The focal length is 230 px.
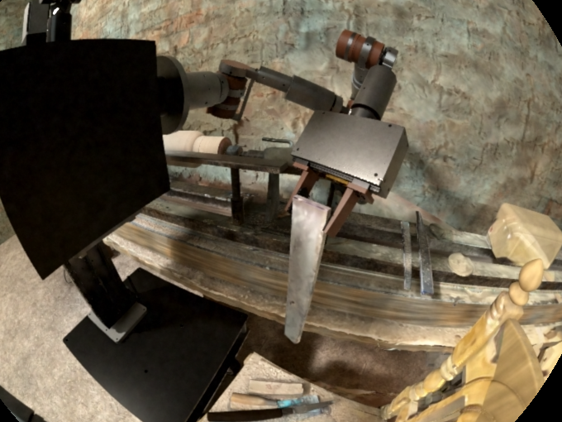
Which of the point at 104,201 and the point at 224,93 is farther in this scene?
the point at 224,93

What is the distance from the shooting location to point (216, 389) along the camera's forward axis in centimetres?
52.1

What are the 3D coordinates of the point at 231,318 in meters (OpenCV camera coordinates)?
(-0.152, 0.346, 0.666)

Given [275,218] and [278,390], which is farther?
[275,218]

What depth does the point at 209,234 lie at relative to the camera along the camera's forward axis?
666 millimetres

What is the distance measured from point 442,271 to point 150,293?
92.5 centimetres

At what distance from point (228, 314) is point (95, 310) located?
0.422 m

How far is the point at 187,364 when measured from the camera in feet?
1.663

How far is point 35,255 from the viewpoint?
157mm

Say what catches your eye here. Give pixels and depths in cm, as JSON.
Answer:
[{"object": "long dark handled chisel", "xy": [216, 418], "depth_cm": 35.1}, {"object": "narrow grey metal bar", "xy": [407, 266], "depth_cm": 46.7}, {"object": "wooden handled chisel", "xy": [236, 402], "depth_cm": 39.8}, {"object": "grey flat steel bar", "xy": [308, 261], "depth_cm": 31.6}, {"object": "flat beige disc", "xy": [456, 265], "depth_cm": 45.3}]

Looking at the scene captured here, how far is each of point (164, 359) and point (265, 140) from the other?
719 millimetres

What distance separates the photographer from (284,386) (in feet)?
1.483

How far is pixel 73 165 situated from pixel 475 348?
572 millimetres

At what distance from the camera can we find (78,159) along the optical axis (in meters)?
0.205

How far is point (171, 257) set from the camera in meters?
0.721

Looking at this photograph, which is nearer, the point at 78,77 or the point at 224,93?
the point at 78,77

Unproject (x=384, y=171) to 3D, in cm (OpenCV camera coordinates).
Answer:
(11.6, -4.3, 23.6)

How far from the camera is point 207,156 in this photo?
528mm
